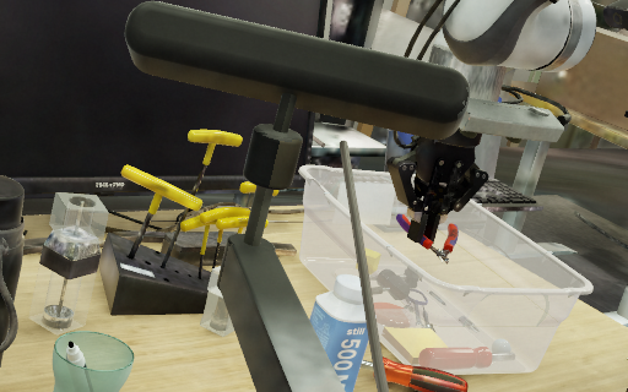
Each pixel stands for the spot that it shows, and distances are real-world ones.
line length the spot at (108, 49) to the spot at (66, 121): 0.1 m
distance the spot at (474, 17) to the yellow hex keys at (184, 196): 0.4 m
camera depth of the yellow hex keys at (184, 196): 1.3 m
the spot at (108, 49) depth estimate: 1.4 m
